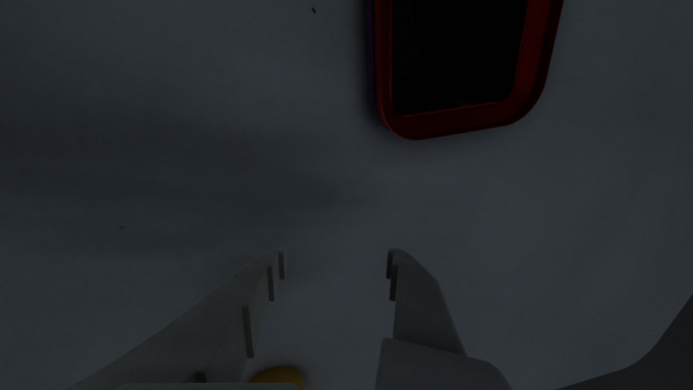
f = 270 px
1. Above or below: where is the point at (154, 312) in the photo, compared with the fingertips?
Below
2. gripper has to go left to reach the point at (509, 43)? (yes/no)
No
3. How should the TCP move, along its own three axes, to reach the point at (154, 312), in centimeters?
left: 9.0 / down: 5.0 / forward: 2.3
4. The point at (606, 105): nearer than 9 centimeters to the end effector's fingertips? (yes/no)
No
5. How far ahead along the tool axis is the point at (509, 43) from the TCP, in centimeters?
4.9
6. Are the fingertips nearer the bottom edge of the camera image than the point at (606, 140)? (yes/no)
Yes
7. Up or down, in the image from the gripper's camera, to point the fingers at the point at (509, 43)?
up
